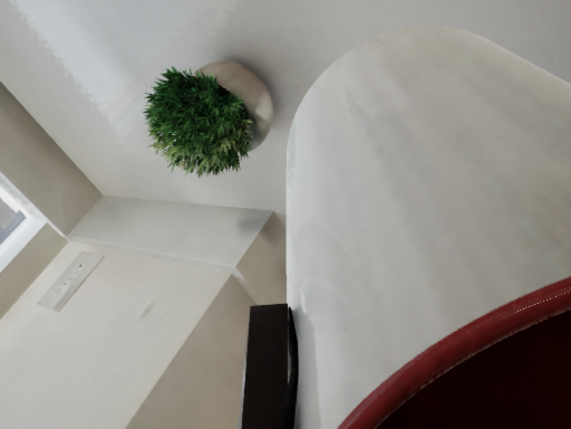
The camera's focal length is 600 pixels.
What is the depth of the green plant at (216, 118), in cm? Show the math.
Actual size ≈ 13.0 cm
Edges: (149, 126), (273, 112)
Size in pixels = √((273 - 149)² + (126 - 112)²) = 125 px
Distance = focal length × actual size / size in pixels = 600 × 13.0 / 125 = 62.4 cm
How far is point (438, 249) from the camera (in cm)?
7.2
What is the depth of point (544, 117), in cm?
9.0
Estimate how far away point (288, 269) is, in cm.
11.8
